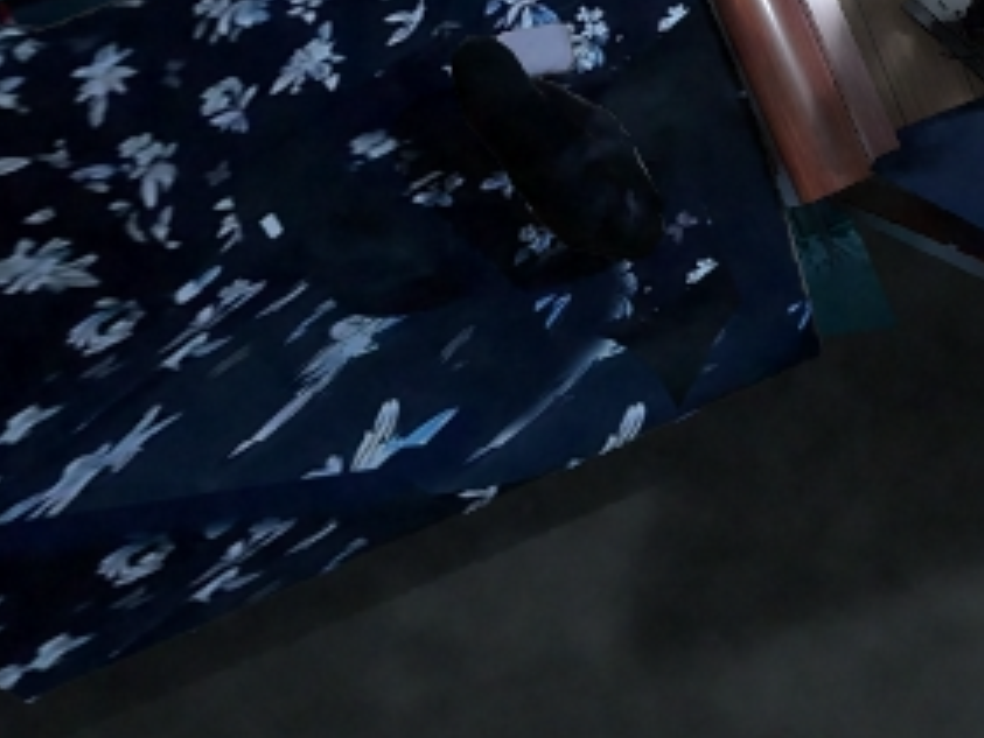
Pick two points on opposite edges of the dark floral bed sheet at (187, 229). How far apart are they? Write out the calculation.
Real size ~ 85.6 cm
Endpoints: (108, 0), (309, 580)
Size in pixels = sqrt((309 - 108)**2 + (580 - 0)**2) = 614 px
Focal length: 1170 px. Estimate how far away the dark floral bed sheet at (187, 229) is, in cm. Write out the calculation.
Distance from the camera = focal length * real size / size in pixels = 1170 * 85.6 / 614 = 163.1 cm
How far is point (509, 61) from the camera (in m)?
1.41
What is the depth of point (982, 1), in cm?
136.8
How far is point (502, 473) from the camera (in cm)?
158.7
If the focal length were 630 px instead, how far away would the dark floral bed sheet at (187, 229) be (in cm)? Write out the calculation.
Distance from the camera = focal length * real size / size in pixels = 630 * 85.6 / 614 = 87.8 cm
